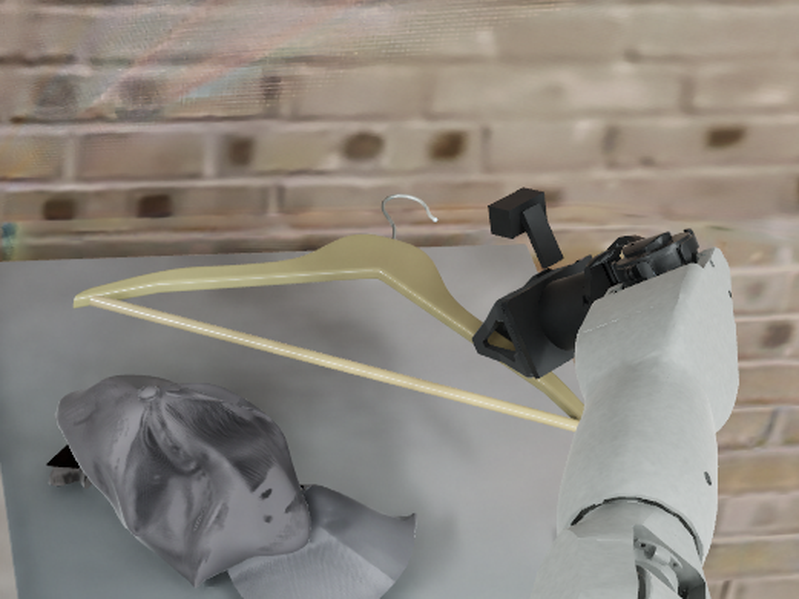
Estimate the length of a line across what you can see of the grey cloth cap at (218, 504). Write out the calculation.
Physical size ≈ 13.2 cm
Edge pixels: (175, 569), (274, 422)
Size in pixels = √((274 - 175)² + (569 - 422)²) = 177 px
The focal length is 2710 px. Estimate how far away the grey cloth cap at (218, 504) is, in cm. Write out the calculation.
Depth = focal length · physical size / size in pixels = 2710 · 13.2 / 177 = 202.1 cm
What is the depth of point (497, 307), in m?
2.124
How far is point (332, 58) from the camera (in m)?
2.384
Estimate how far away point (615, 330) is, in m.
1.925
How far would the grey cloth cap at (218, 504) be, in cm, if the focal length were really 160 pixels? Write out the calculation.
Depth = focal length · physical size / size in pixels = 160 · 13.2 / 177 = 11.9 cm
